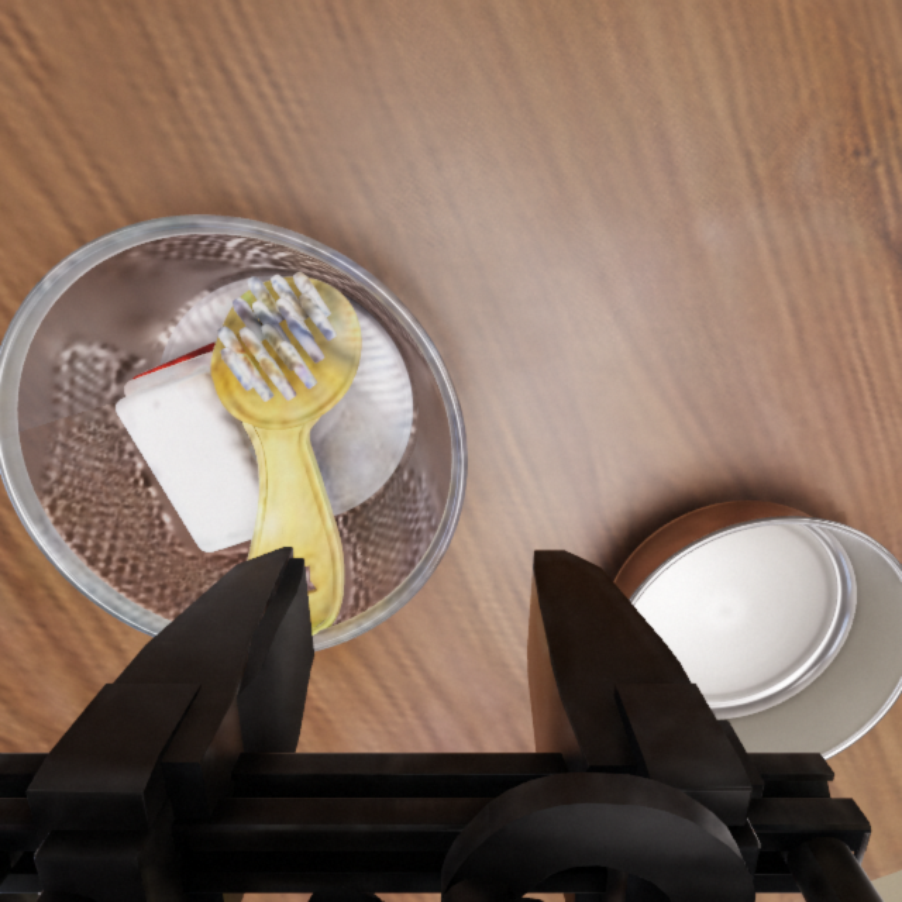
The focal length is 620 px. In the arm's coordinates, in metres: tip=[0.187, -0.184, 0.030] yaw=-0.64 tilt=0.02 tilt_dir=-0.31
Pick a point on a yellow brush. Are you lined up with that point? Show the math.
Yellow brush: pixel (302, 348)
Going straight down, the gripper lands at: (426, 461)
Offset right in the picture ≈ -0.036 m
Offset up in the picture ≈ 0.033 m
Picture right, in the arm's axes = (cos(yaw), sin(yaw)) = (cos(-0.64), sin(-0.64)) = (0.802, -0.597)
Picture up, in the arm's axes = (-sin(yaw), cos(yaw)) = (0.597, 0.802)
Move = offset right × picture right + offset up × picture up = -0.036 × (0.802, -0.597) + 0.033 × (0.597, 0.802) = (-0.009, 0.048) m
Goal = tip + move = (0.187, -0.184) + (-0.009, 0.048) = (0.178, -0.136) m
Distance to move = √((-0.009)² + 0.048²) = 0.049 m
Lined up (within 0.02 m)? 0.049 ≥ 0.02, so no
